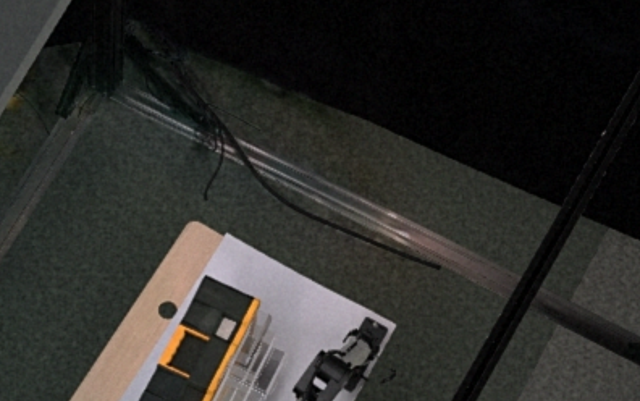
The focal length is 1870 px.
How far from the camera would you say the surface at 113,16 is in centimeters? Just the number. 525
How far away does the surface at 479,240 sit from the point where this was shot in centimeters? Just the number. 559
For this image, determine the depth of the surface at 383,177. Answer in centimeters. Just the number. 564
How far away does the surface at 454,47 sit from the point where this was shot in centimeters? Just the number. 514
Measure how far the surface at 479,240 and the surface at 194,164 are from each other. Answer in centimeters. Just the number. 88
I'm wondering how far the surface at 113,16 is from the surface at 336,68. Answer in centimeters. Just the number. 68
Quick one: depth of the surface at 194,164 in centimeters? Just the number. 560
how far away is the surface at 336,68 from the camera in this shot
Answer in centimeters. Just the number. 550
